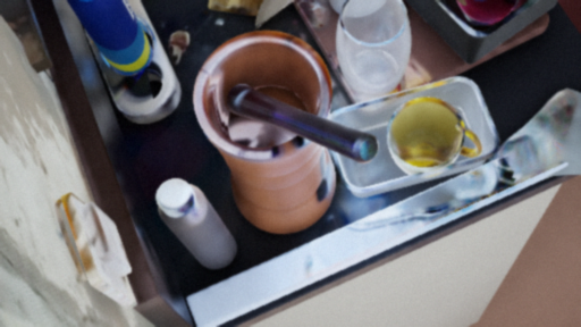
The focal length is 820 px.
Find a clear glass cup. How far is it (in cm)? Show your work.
Position in the image: (375, 68)
Edge pixels: (335, 48), (410, 48)
Apparent size = 410 - 335 = 75 px
True size ≈ 8.0 cm
Distance from the camera = focal length × true size / apparent size = 820 × 8.0 / 75 = 87.5 cm
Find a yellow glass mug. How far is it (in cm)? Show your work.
Position in the image: (418, 128)
Edge pixels: (388, 147), (462, 121)
Apparent size = √((462 - 388)² + (147 - 121)²) = 78 px
True size ≈ 8.7 cm
Distance from the camera = focal length × true size / apparent size = 820 × 8.7 / 78 = 91.5 cm
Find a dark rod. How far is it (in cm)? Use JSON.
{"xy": [342, 143], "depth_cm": 68.1}
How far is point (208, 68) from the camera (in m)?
0.791
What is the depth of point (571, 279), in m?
1.884
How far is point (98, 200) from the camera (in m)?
0.780
